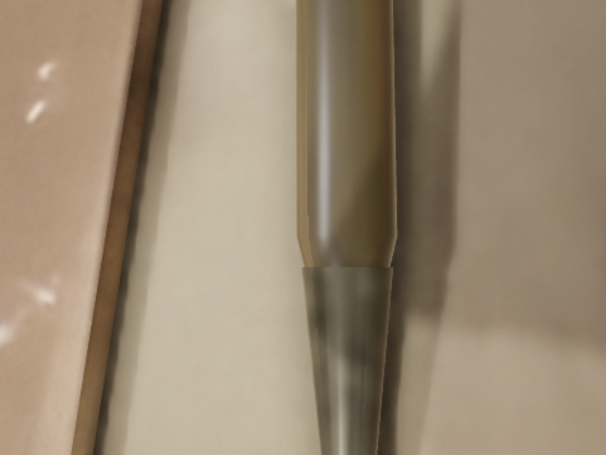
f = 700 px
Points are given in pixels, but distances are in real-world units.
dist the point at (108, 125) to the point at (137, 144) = 1.1 cm
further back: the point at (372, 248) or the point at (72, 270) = the point at (72, 270)
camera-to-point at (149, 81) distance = 18.9 cm
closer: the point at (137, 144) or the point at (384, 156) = the point at (384, 156)
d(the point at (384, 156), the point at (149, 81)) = 7.5 cm
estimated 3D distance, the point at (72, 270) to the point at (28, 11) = 7.4 cm
